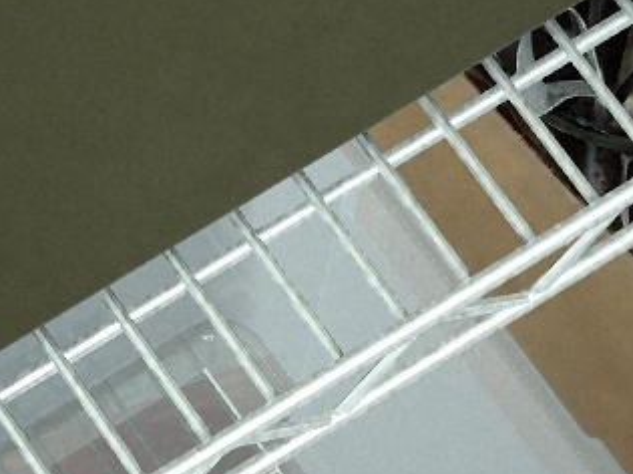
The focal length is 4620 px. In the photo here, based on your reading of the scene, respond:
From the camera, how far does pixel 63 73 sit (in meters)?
1.079

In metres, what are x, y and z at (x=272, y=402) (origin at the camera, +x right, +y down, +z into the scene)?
(-0.011, 0.042, 1.179)

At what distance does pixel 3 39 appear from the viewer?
1.048m

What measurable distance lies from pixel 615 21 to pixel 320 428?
0.446 feet

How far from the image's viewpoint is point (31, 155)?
43.42 inches

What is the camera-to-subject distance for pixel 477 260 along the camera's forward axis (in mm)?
1945

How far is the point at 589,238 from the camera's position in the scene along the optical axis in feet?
3.969

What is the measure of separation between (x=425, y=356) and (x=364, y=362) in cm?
3.3

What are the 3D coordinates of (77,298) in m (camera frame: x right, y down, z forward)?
(-0.061, 0.016, 1.183)

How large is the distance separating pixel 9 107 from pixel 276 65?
91mm

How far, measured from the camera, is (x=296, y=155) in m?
1.191

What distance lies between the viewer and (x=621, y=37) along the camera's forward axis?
77.96 inches

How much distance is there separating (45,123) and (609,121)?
81.2 centimetres

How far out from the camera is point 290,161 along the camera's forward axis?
1.192m

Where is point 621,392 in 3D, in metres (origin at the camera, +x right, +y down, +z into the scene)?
(0.126, 0.064, 1.909)

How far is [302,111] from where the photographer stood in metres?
1.172
